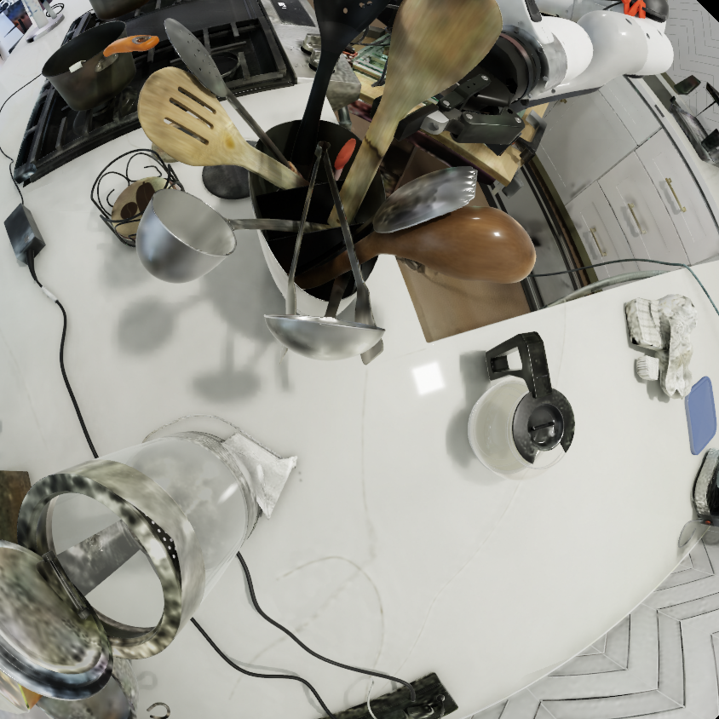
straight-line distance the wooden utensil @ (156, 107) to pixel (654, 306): 72.4 centimeters
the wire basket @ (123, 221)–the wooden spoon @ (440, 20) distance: 37.2 centimeters
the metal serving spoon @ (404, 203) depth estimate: 24.0 centimeters
